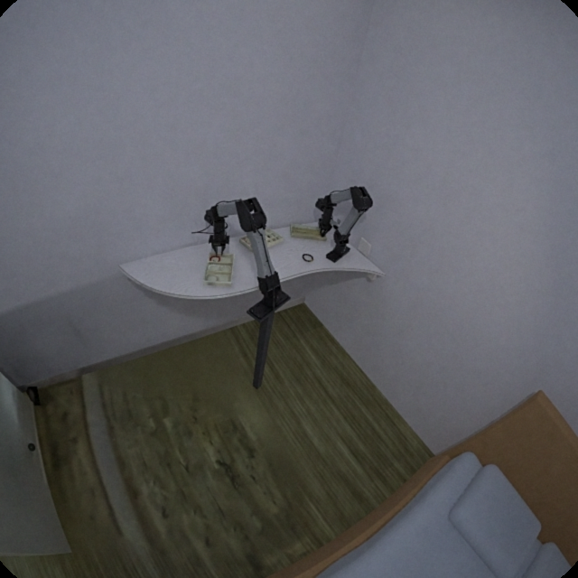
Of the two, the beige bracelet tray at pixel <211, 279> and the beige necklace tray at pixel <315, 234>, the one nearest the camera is the beige bracelet tray.
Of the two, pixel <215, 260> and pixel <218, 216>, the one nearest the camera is pixel <218, 216>.
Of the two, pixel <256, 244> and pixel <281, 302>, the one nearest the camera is pixel <256, 244>.
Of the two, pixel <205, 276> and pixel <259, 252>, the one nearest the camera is pixel <259, 252>.
